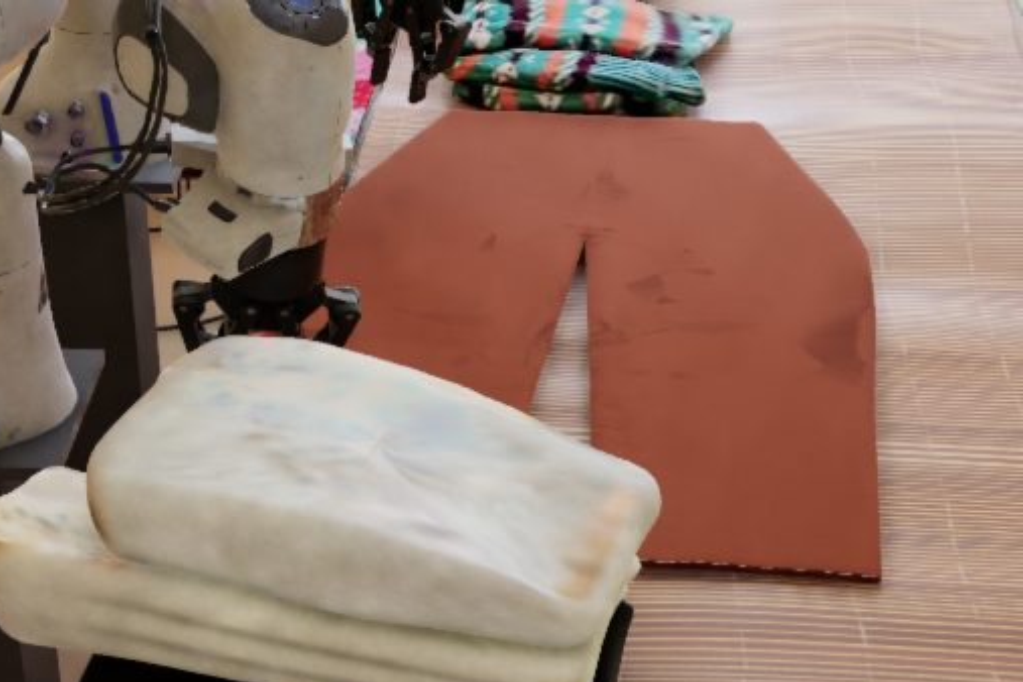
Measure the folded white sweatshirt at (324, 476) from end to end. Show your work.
Actual size: about 33.3 cm
Opposite edges: (113, 424), (635, 553)
Size in the image = sqrt((635 - 113)^2 + (553 - 424)^2) = 538 px
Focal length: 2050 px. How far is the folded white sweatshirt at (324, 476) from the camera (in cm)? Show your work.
Depth = focal length * actual size / size in the image = 2050 * 33.3 / 538 = 126.9 cm
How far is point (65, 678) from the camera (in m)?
2.310
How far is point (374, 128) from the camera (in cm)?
221.1
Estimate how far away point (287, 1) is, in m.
1.308
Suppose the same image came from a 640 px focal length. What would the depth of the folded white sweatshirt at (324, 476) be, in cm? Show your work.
Depth = focal length * actual size / size in the image = 640 * 33.3 / 538 = 39.6 cm
